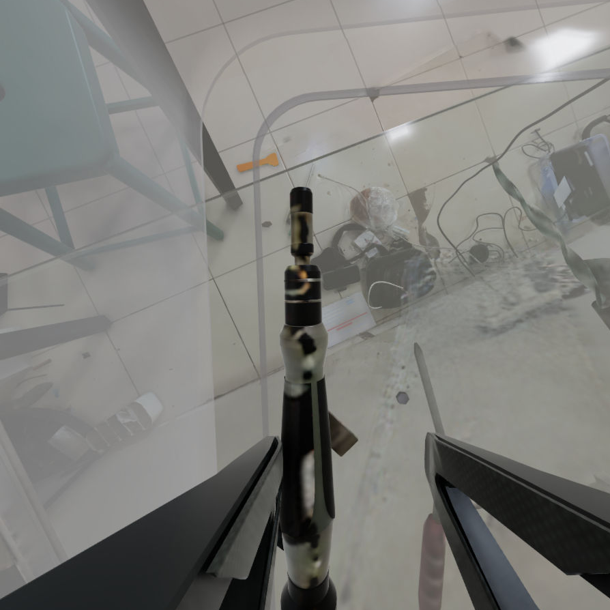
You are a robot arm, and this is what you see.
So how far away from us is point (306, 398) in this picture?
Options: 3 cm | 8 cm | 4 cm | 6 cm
8 cm
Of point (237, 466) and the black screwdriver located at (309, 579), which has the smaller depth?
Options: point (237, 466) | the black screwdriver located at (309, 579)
point (237, 466)
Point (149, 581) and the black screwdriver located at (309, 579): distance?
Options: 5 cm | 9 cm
9 cm
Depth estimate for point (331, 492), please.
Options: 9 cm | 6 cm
9 cm
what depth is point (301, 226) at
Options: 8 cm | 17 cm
8 cm
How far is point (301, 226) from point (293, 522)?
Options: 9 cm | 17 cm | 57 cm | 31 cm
9 cm
